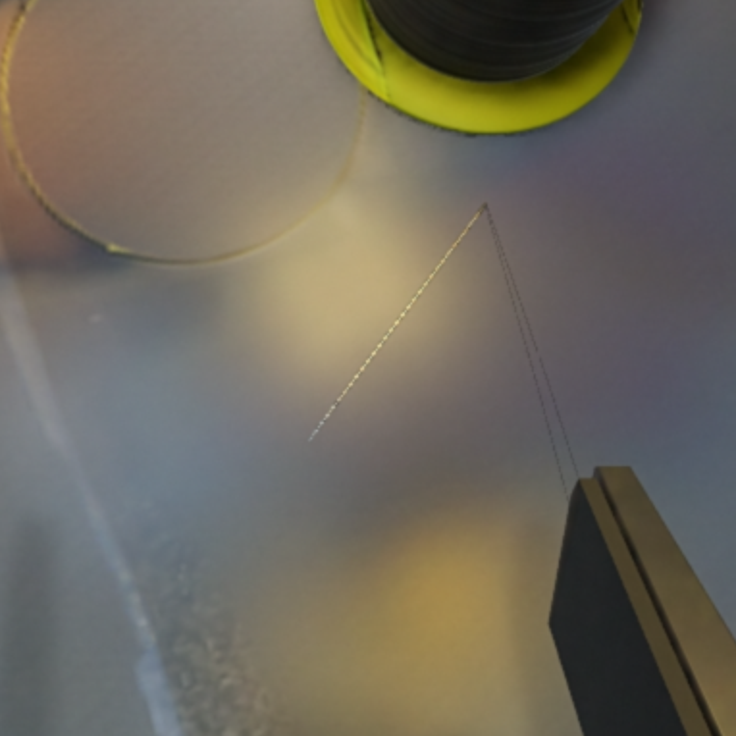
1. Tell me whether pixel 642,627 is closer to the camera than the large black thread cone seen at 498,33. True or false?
True.
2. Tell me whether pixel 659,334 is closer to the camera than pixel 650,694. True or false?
False.
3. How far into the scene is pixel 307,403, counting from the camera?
Around 177 millimeters.
